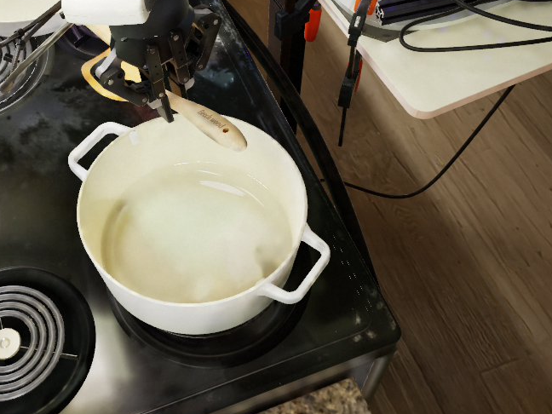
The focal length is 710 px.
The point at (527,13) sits 1.04 meters from the camera.
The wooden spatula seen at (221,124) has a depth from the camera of 0.62 meters.
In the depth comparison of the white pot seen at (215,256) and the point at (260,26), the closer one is the white pot seen at (215,256).
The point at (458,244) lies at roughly 1.92 meters from the camera.
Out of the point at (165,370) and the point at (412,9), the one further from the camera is the point at (412,9).
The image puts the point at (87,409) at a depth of 0.75 meters.
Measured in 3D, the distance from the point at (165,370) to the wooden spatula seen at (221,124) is 0.31 meters.
